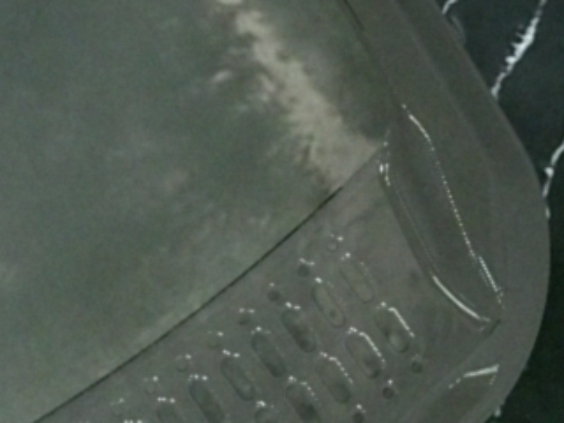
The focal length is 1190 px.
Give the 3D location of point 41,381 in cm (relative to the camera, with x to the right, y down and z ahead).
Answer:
(-7.7, 5.4, 37.4)

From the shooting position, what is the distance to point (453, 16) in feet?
1.336

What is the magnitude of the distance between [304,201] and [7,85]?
0.340ft

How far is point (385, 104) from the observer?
37.8 cm

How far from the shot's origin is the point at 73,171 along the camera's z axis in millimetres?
386

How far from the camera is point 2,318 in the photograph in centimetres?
37.6

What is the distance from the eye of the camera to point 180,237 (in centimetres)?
38.5

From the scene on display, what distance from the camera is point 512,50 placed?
0.407 meters

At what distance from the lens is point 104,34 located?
393mm

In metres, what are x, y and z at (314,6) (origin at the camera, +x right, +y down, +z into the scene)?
(0.010, -0.066, 0.386)

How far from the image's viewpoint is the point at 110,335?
0.378 meters

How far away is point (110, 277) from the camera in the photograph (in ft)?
1.251

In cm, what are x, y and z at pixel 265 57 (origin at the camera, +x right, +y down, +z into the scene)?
(-0.6, -5.1, 39.7)
